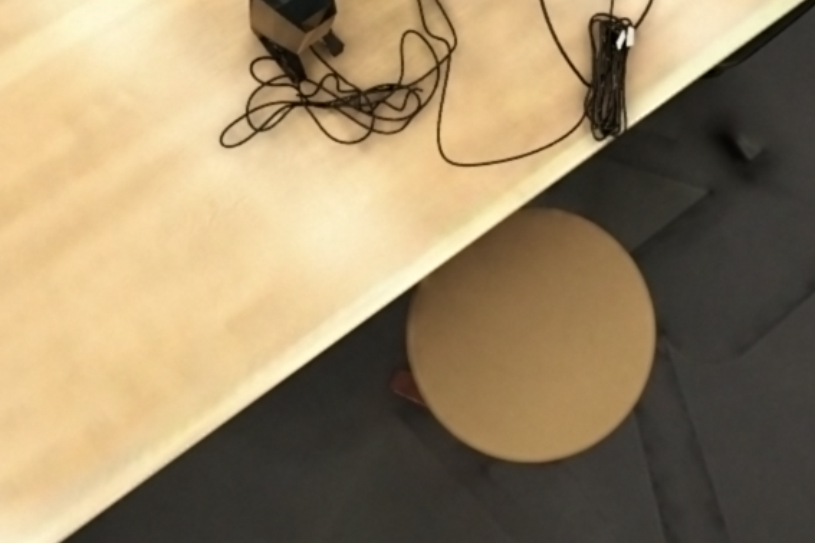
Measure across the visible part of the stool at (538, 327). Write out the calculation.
Physical size ≈ 33.2 cm
Endpoints: (457, 437), (608, 232)
Size in pixels = √((608 - 457)² + (437 - 232)²) = 255 px
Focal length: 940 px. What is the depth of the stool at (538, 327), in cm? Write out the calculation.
Depth = focal length · physical size / size in pixels = 940 · 33.2 / 255 = 122.4 cm
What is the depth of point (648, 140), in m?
1.988
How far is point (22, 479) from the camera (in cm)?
80.6
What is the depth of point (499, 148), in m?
0.921
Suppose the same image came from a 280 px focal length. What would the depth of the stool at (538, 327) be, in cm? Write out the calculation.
Depth = focal length · physical size / size in pixels = 280 · 33.2 / 255 = 36.5 cm
